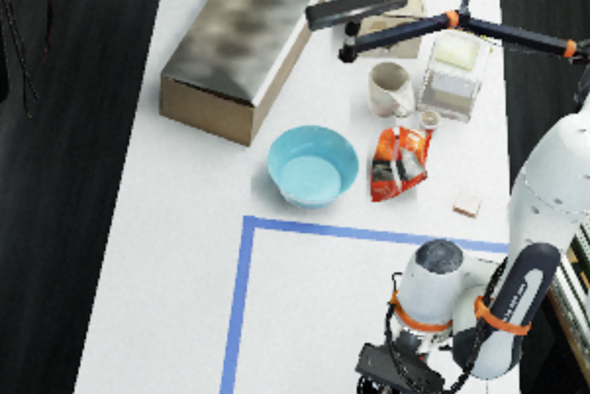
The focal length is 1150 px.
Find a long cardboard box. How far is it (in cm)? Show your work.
Location: (263, 16)
Endpoints: (198, 15), (293, 68)
Apparent span = √((293 − 198)² + (68 − 15)²) = 109 px
True span ≈ 22.2 cm
Distance from the camera = focal length × true span / apparent span = 1150 × 22.2 / 109 = 234.2 cm
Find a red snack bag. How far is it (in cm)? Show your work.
Location: (393, 171)
Endpoints: (395, 195), (406, 127)
Apparent span = √((406 − 395)² + (195 − 127)²) = 69 px
True span ≈ 13.7 cm
Distance from the camera = focal length × true span / apparent span = 1150 × 13.7 / 69 = 228.3 cm
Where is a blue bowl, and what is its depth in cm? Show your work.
Location: (296, 167)
Endpoints: (281, 133), (341, 193)
Apparent span = √((341 − 281)² + (193 − 133)²) = 85 px
True span ≈ 16.6 cm
Distance from the camera = focal length × true span / apparent span = 1150 × 16.6 / 85 = 224.6 cm
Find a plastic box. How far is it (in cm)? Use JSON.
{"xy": [440, 95], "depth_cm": 238.5}
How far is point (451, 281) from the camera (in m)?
1.670
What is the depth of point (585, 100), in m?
1.579
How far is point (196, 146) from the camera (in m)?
2.264
